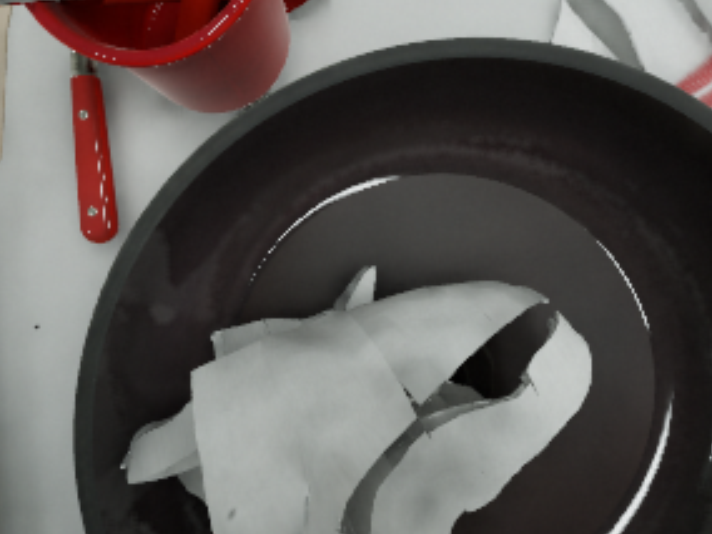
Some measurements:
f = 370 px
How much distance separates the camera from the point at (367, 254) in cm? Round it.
~20 centimeters

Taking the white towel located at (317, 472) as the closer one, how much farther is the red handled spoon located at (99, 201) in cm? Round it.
~7 centimeters

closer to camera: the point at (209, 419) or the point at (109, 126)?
the point at (209, 419)

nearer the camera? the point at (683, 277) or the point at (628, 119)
the point at (628, 119)

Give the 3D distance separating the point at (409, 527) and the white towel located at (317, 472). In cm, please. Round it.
~5 centimeters

